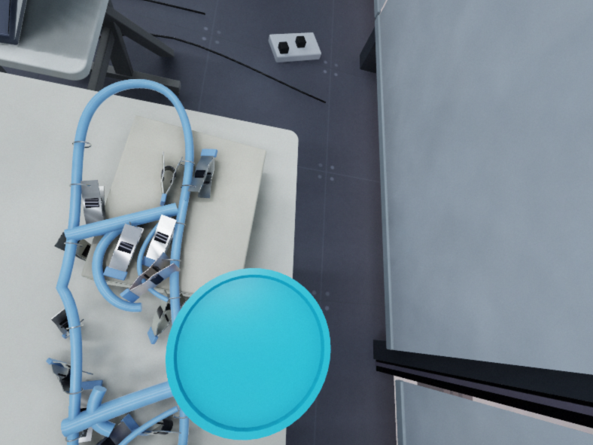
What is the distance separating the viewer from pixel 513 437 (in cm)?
51.0

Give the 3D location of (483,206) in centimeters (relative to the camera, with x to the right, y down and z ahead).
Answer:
(38.2, -3.1, 64.4)

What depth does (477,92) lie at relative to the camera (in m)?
0.706

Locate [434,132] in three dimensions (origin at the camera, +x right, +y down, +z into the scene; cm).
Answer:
(36.3, -23.4, 84.3)

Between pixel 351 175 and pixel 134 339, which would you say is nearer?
pixel 134 339

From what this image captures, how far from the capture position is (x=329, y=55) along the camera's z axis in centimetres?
146.2

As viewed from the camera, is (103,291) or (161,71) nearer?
(103,291)

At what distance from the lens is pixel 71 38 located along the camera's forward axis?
0.475 meters

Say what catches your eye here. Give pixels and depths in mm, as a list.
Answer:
- blue clothes hanger [92, 395]: 265 mm

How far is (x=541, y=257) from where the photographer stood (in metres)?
0.509

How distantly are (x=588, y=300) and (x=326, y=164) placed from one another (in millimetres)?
967

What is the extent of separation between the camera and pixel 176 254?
11.82 inches

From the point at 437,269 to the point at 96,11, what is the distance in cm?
79.3

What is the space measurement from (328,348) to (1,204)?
36.5 cm

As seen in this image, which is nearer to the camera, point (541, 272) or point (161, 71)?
point (541, 272)

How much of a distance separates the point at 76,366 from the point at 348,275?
983 mm

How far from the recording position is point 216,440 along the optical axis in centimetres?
31.3

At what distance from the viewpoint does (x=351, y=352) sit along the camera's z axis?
1.089m
